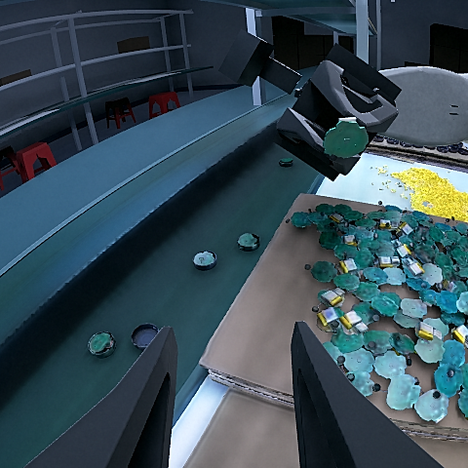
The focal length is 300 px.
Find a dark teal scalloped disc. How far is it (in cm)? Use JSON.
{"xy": [424, 254], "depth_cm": 27.8}
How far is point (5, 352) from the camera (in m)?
0.26
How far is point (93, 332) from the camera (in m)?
0.29
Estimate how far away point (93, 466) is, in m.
0.04
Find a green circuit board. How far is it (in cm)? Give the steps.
Pixel: (324, 267)
Edges: (311, 272), (337, 272)
Apparent span = 337 - 311 = 26 px
Actual span ≈ 2.6 cm
Depth = focal length · actual span / apparent span = 300 · 2.6 / 26 = 30.0 cm
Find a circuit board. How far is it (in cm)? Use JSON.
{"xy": [337, 138], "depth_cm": 14.6}
